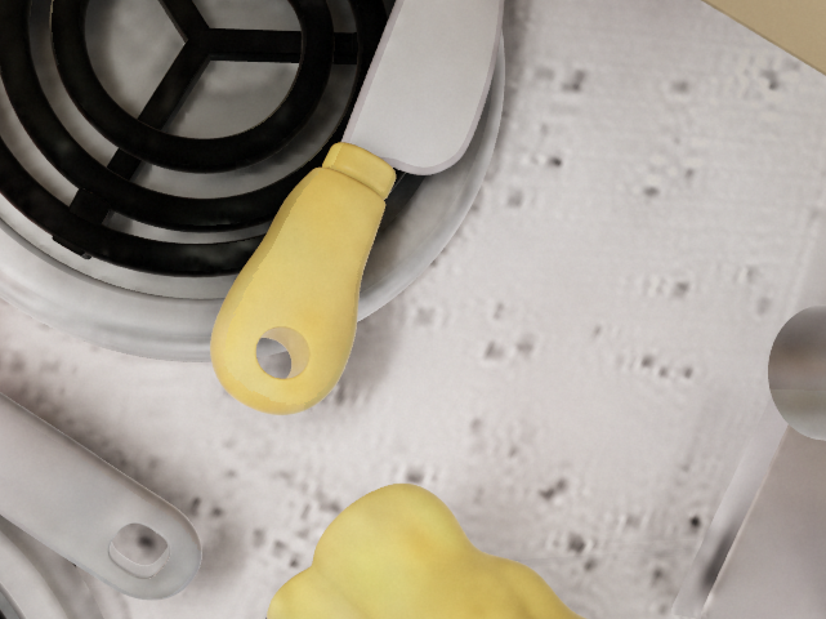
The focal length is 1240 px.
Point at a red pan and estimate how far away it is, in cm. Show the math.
Pixel: (59, 501)
Endpoints: (16, 525), (73, 439)
Size in pixels = sqrt((73 - 16)^2 + (525 - 439)^2) = 103 px
True size ≈ 1.9 cm
Distance = focal length * true size / size in pixels = 1240 * 1.9 / 103 = 22.9 cm
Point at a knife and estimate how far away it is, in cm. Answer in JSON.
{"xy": [445, 101], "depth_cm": 26.1}
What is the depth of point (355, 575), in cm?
19.3
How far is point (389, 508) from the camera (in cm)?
19.5
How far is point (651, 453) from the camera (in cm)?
28.7
